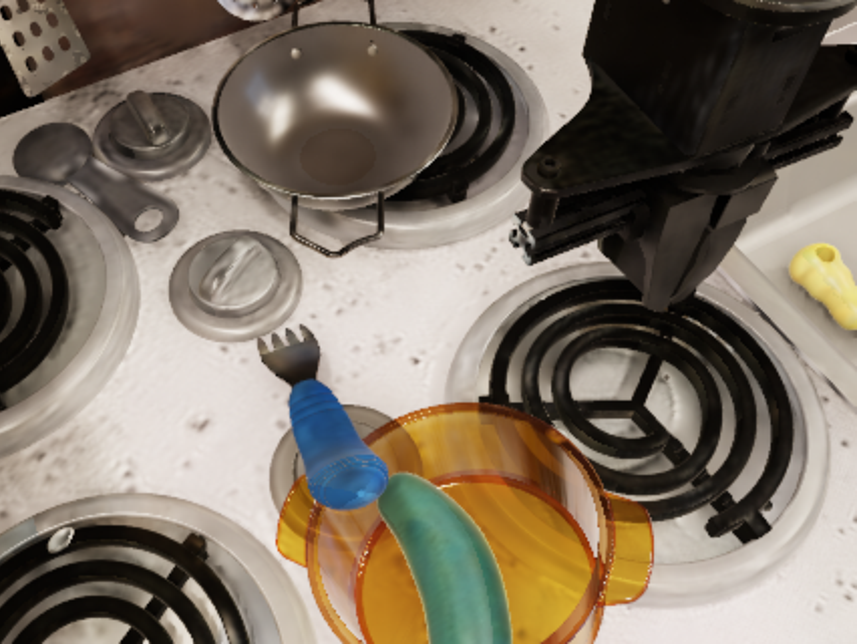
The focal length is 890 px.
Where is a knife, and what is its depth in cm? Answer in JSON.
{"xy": [823, 284], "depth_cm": 41.8}
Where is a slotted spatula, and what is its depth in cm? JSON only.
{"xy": [79, 47], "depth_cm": 34.2}
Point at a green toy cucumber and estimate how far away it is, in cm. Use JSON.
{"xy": [451, 534], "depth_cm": 26.1}
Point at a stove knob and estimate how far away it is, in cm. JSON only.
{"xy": [244, 286], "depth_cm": 34.8}
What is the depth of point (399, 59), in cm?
37.2
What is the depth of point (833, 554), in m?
0.296
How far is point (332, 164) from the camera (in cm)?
37.1
